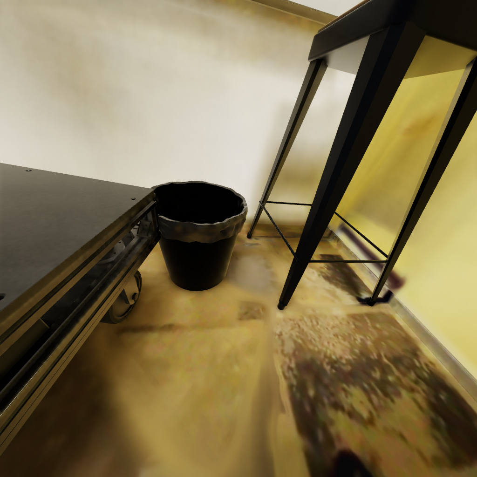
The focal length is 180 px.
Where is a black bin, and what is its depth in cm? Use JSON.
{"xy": [204, 232], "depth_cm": 44.6}
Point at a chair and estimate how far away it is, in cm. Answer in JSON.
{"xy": [404, 33], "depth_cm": 27.9}
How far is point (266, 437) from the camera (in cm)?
37.6
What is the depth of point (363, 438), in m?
0.40
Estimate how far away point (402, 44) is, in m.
0.29
